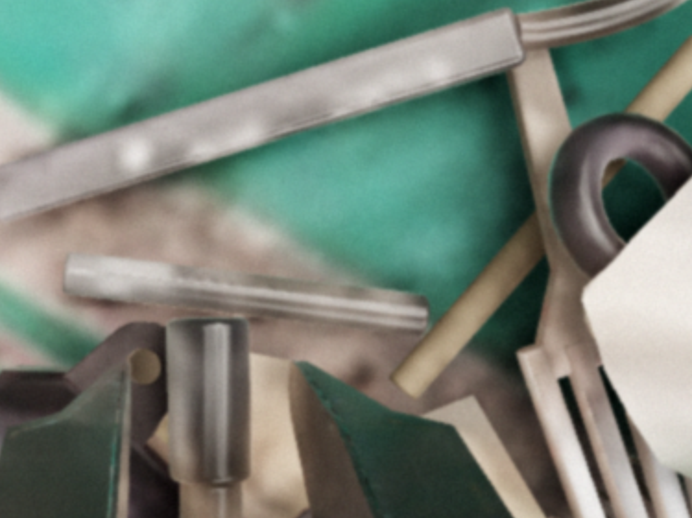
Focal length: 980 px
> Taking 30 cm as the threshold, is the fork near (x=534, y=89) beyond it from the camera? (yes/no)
No.
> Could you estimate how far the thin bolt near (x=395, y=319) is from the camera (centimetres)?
About 16.0 cm.
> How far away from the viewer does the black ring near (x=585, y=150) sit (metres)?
About 0.149 m.
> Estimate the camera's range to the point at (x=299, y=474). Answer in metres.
About 0.157 m.
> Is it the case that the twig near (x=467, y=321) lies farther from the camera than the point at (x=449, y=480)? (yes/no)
Yes.
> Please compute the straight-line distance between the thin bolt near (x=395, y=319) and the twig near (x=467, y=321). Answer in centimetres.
About 1.2 cm.
